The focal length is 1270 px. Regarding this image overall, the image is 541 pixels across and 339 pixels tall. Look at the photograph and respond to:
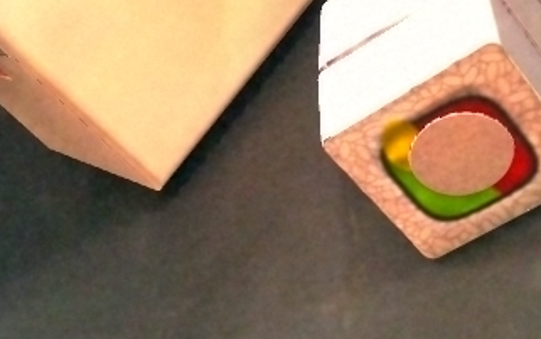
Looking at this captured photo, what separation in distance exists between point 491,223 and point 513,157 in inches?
0.63

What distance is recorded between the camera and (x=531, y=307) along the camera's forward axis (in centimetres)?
21.9

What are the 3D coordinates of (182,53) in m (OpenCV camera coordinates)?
(-0.022, -0.029, 0.314)

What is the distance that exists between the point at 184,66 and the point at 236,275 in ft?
0.20

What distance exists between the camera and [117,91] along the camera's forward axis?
0.31 metres

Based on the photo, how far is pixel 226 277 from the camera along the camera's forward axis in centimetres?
28.4

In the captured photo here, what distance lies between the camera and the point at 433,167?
0.23 m

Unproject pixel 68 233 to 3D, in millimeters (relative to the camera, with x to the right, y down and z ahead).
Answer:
(-55, 17, 346)

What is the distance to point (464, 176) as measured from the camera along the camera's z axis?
8.99 inches

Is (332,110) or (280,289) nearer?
(332,110)

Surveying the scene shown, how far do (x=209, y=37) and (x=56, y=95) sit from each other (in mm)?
42

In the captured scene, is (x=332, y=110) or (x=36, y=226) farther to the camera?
(x=36, y=226)

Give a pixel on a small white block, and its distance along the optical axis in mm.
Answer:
(460, 96), 218 mm

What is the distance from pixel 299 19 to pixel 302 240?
0.09 m

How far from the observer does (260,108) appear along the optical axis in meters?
0.32

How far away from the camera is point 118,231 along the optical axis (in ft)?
1.08

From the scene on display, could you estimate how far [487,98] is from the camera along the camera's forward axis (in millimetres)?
218

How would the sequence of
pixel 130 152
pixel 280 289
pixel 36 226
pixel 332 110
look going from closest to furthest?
pixel 332 110, pixel 280 289, pixel 130 152, pixel 36 226
